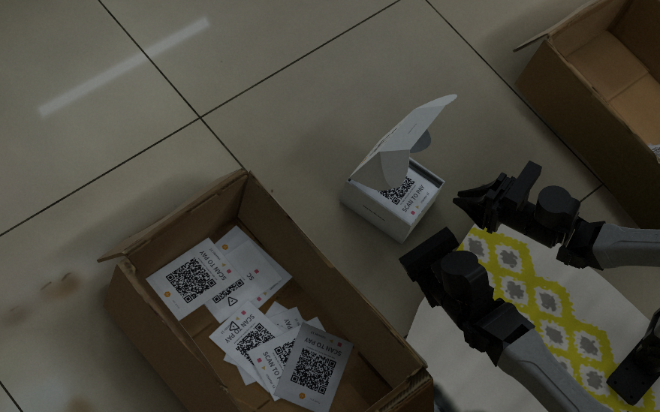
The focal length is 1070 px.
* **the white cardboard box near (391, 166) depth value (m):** 1.89
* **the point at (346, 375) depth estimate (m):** 1.94
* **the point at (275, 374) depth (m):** 1.91
